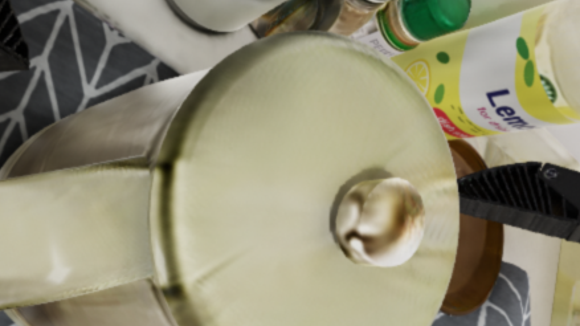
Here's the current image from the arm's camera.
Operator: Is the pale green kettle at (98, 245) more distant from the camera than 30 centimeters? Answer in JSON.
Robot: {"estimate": false}
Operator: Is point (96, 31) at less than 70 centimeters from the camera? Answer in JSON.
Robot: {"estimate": true}
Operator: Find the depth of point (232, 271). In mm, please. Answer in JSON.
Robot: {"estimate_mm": 185}
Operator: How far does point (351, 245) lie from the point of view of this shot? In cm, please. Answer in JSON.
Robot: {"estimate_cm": 19.7}
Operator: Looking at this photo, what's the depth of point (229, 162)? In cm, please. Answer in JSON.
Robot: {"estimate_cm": 18.8}
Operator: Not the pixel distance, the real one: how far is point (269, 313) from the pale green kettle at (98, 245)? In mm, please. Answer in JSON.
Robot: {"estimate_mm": 55}
